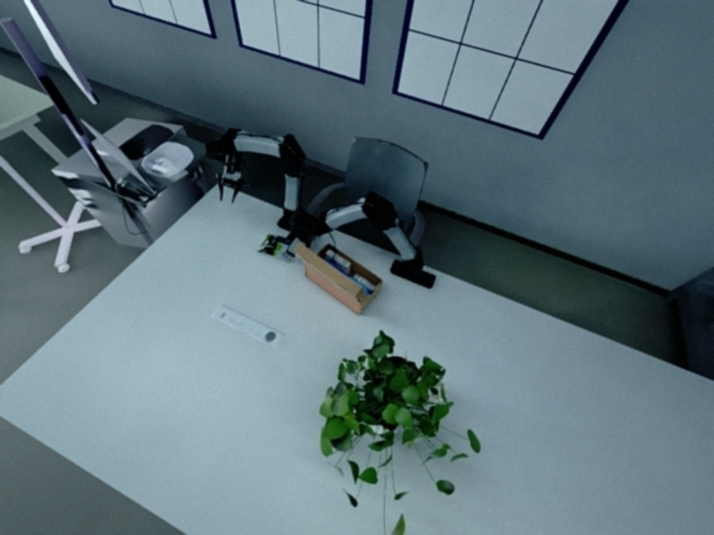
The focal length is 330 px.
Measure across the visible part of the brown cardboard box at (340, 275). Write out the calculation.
Physical size ≈ 37.3 cm
Edge pixels: (298, 244), (372, 299)
Size in pixels = √((372 - 298)² + (299 - 244)²) = 92 px
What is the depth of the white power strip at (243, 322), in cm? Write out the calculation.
Physical size ≈ 29.5 cm
Edge pixels: (215, 309), (280, 341)
Size in pixels = √((280 - 215)² + (341 - 309)²) = 72 px
Depth = focal length · physical size / size in pixels = 330 · 29.5 / 72 = 135.2 cm
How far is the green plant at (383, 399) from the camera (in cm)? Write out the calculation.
Physical size ≈ 36.5 cm
Edge pixels: (325, 397), (453, 402)
Size in pixels = √((453 - 325)² + (402 - 397)²) = 128 px
Depth = focal length · physical size / size in pixels = 330 · 36.5 / 128 = 94.1 cm
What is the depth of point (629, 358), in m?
1.31
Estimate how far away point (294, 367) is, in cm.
118.7
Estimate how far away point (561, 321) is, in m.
1.39
